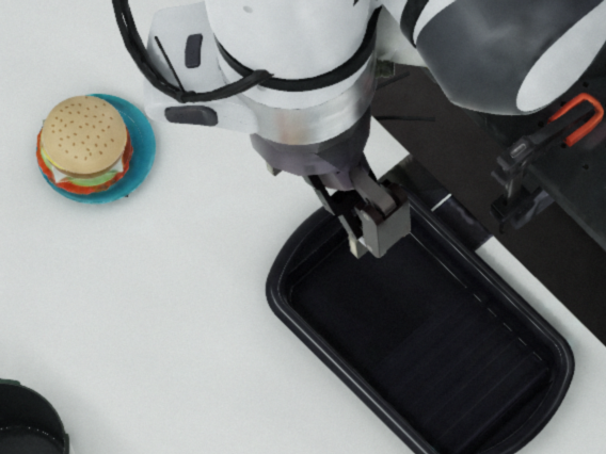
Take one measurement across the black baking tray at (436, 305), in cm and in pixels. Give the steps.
Physical size: about 25.8 cm
Edge pixels: (309, 215), (532, 438)
Size in pixels = sqrt((532 - 309)^2 + (438 - 215)^2) = 315 px
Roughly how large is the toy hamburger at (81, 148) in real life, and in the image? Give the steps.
Physical size: about 8.3 cm
Edge pixels: (49, 181), (118, 112)
Size in pixels = sqrt((118 - 49)^2 + (181 - 112)^2) = 98 px
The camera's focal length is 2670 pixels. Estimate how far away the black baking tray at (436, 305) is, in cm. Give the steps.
Depth = focal length * physical size / size in pixels = 2670 * 25.8 / 315 = 218.7 cm
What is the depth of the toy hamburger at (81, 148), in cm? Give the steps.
Depth = focal length * physical size / size in pixels = 2670 * 8.3 / 98 = 226.1 cm
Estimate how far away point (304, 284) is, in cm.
218.0
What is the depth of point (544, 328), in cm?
213.5
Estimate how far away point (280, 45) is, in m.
1.39
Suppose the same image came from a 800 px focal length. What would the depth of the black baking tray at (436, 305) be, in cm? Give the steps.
Depth = focal length * physical size / size in pixels = 800 * 25.8 / 315 = 65.5 cm
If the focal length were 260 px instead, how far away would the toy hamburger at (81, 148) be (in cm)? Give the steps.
Depth = focal length * physical size / size in pixels = 260 * 8.3 / 98 = 22.0 cm
